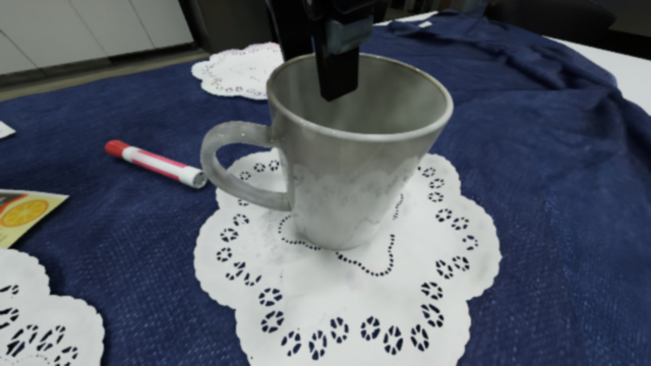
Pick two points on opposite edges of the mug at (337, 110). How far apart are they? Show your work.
Physical span ≈ 12.5 cm
Opposite edges: (273, 210), (374, 55)
Apparent span = √((374 - 273)² + (210 - 55)²) = 185 px
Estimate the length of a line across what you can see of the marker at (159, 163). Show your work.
Physical span ≈ 9.3 cm
Opposite edges: (124, 149), (206, 182)
Apparent span = √((206 - 124)² + (182 - 149)²) = 88 px
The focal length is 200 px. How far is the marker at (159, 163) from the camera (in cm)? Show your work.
Distance = focal length × physical span / apparent span = 200 × 9.3 / 88 = 21.1 cm
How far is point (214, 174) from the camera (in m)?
0.106
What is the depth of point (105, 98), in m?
0.299
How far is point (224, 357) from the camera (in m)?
0.125
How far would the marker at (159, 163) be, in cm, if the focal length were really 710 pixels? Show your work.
Distance = focal length × physical span / apparent span = 710 × 9.3 / 88 = 75.0 cm
